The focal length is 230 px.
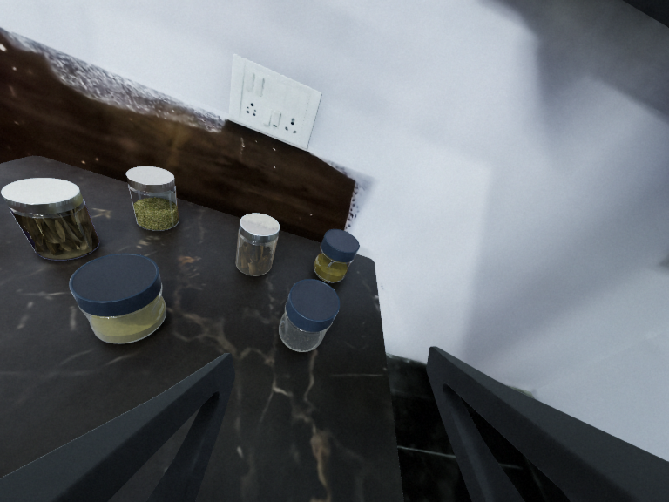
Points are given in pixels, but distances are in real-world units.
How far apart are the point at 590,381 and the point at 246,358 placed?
68.64 inches

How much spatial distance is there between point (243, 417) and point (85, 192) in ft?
2.014

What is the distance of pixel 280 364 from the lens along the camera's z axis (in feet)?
1.269

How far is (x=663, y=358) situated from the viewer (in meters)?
0.993

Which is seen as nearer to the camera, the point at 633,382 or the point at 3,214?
the point at 3,214

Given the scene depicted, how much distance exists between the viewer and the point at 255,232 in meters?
0.442

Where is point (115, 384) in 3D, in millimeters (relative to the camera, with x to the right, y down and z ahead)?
(-285, 174, 301)

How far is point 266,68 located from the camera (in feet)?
1.834

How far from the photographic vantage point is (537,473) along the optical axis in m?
1.072

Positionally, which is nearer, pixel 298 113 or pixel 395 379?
pixel 298 113

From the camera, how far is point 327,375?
1.308 ft

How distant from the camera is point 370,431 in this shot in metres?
0.356

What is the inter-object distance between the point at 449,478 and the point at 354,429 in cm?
105.3

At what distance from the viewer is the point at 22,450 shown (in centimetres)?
24.0

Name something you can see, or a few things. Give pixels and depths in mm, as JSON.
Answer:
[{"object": "coriander powder jar", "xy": [331, 272], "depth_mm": 538}, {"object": "black pepper jar", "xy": [302, 342], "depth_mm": 384}, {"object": "green herb jar", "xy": [152, 206], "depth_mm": 473}]

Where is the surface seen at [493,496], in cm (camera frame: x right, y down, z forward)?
(4.8, 7.4, 7.0)

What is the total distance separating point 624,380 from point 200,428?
1804mm

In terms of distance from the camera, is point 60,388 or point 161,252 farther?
point 161,252
